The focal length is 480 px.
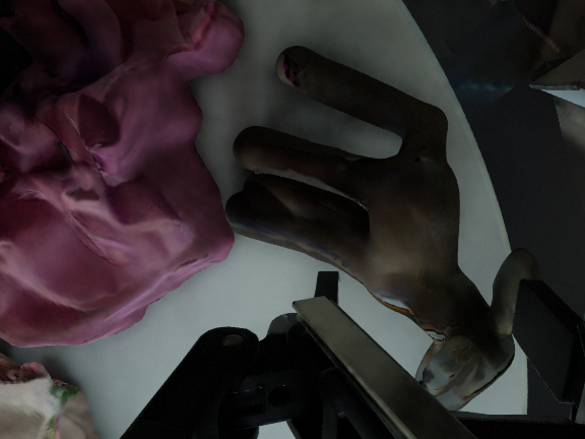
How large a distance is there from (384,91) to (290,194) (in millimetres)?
73

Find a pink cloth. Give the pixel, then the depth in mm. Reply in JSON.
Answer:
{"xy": [50, 175], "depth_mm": 246}

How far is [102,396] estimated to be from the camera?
33.8cm

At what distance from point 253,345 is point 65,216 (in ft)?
0.603

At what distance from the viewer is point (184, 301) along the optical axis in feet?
1.022

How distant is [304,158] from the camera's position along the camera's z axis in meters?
0.235

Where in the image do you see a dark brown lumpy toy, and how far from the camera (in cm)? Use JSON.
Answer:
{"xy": [399, 258], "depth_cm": 21.8}

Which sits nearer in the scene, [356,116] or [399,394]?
[399,394]

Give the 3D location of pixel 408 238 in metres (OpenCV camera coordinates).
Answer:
(0.052, 0.008, 0.208)

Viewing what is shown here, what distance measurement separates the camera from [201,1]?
240 millimetres

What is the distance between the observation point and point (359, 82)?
0.234 meters

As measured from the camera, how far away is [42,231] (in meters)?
0.264

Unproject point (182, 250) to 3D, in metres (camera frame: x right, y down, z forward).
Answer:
(-0.060, 0.017, 0.266)

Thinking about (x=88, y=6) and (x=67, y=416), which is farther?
(x=67, y=416)

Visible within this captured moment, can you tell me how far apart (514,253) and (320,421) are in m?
0.148

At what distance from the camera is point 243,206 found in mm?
263

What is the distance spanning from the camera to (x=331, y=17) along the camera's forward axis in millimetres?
255

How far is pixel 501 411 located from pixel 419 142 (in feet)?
0.682

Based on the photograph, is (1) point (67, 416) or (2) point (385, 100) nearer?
(2) point (385, 100)
